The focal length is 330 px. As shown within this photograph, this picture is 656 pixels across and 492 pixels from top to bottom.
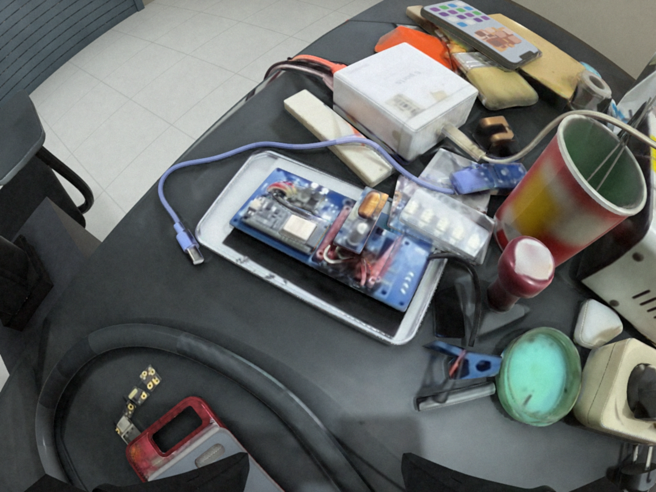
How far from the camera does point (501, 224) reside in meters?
0.223

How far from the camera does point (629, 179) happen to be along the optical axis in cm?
14.9

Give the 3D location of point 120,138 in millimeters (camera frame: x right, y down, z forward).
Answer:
(-940, -486, 1254)

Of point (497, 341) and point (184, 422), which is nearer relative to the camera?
point (184, 422)

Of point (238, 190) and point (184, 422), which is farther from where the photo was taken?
point (238, 190)

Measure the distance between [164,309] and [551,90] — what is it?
1.420 ft

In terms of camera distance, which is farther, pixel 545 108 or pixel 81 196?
pixel 81 196

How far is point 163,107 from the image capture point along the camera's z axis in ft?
4.335

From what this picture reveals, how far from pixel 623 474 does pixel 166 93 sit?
1828 millimetres

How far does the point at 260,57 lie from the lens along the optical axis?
4.757ft

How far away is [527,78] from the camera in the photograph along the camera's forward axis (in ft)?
0.975

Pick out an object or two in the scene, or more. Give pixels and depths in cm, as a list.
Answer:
- red rimmed case (148,462): 16.4 cm
- black hose (53,391): 16.8 cm
- small black slab (442,305): 21.0 cm
- white square box (396,119): 22.8 cm
- blue circuit board (327,223): 22.4 cm
- teal round dish (545,370): 19.0 cm

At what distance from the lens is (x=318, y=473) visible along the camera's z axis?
172mm

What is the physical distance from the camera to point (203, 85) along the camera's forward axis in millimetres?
1372

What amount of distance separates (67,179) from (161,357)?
561mm

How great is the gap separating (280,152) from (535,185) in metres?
0.195

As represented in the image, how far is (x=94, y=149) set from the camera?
4.060ft

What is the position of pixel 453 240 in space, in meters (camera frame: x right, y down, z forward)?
(0.085, -0.004, 0.215)
